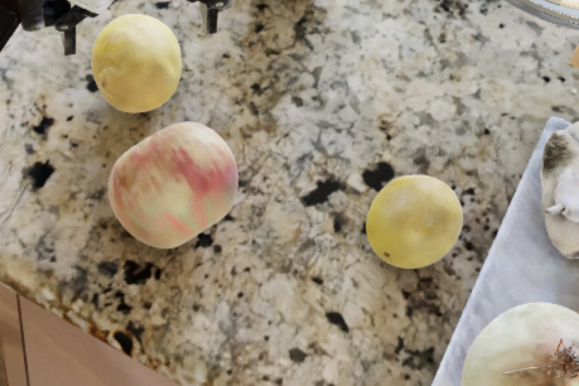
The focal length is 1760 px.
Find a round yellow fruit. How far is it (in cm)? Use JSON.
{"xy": [424, 222], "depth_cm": 111.5}
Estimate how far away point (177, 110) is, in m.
1.209
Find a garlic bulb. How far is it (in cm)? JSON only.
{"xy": [572, 173], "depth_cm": 113.4}
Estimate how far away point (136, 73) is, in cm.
115.9
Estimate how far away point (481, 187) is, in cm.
118.5
